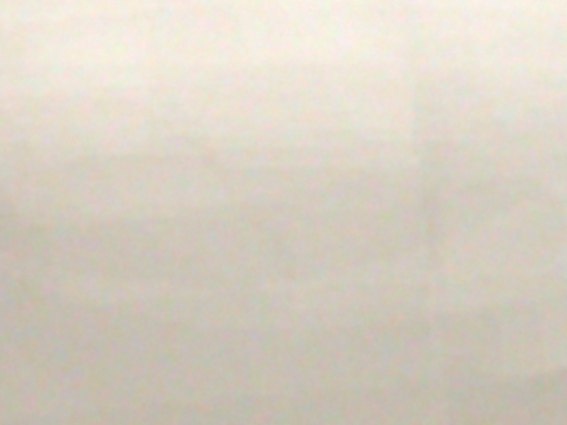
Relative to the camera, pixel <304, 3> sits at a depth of 52 mm.
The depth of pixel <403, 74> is 53 mm.
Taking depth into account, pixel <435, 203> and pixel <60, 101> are 22 mm apart.
